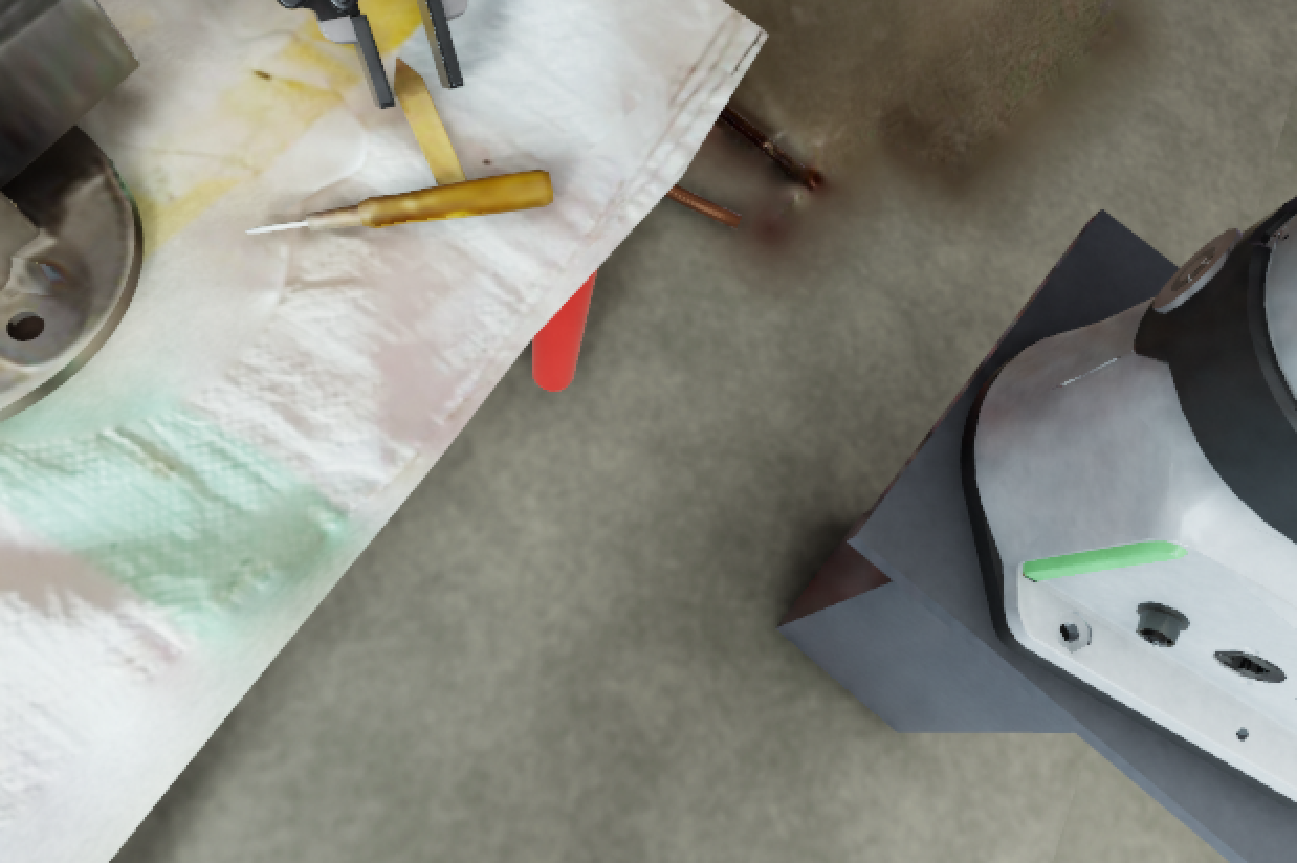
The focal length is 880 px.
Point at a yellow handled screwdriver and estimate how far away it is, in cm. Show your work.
Location: (535, 189)
Opposite edges: (249, 229), (553, 186)
Size in the image = √((553 - 249)² + (229 - 186)²) = 307 px
Physical size ≈ 13.2 cm
Depth = focal length × physical size / size in the image = 880 × 13.2 / 307 = 37.8 cm
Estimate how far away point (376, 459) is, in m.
0.360
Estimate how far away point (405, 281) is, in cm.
38.7
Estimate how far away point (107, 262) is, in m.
0.358
